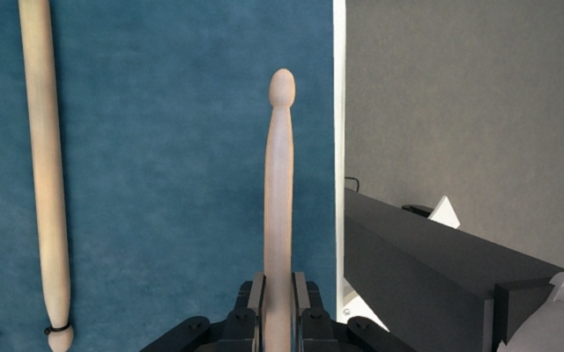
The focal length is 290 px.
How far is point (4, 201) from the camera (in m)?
0.194
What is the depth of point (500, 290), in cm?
26.2
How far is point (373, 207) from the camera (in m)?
0.672
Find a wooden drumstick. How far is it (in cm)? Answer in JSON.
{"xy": [273, 214], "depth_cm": 14.9}
